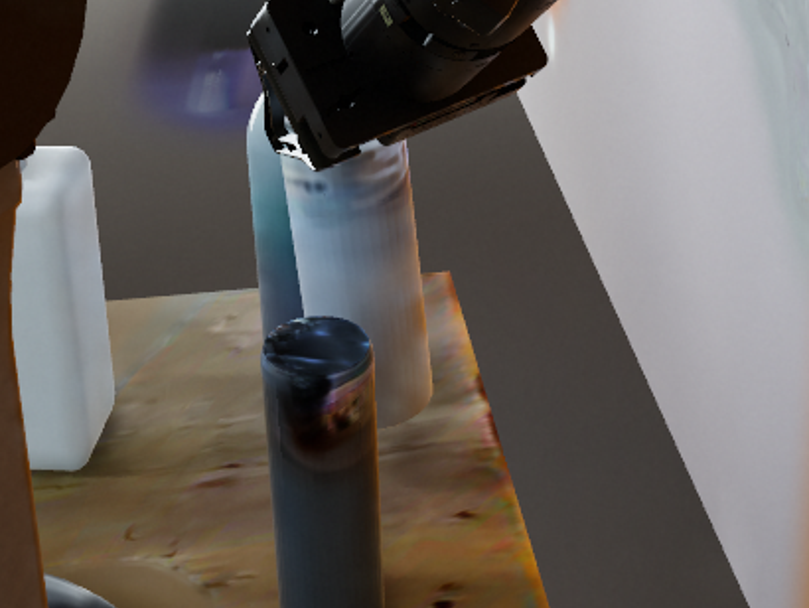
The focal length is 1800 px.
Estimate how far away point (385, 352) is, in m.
0.804
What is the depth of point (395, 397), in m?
0.818
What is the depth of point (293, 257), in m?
0.853
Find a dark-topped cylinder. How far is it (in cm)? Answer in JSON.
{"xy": [316, 460], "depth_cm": 70.9}
